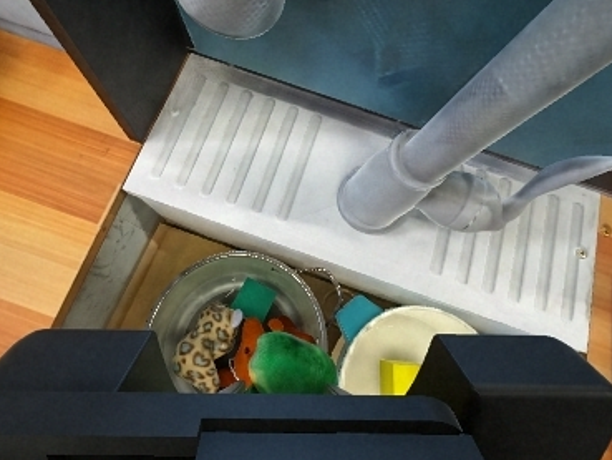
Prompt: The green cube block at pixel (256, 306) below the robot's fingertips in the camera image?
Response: No

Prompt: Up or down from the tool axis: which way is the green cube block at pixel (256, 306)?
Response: down

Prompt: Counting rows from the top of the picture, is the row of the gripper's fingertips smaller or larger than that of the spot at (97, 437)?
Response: Smaller

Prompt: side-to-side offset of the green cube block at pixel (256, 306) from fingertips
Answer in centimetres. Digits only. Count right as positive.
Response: -2.1

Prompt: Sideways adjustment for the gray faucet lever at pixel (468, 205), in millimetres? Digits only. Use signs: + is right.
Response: +96

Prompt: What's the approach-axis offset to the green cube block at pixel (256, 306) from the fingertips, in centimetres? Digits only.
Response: 11.7

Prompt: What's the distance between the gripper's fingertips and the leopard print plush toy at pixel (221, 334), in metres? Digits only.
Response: 0.119

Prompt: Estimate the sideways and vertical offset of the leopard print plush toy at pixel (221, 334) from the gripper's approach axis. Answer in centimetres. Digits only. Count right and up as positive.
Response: (-4.6, -5.6)

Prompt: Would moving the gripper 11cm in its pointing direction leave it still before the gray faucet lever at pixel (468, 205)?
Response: No

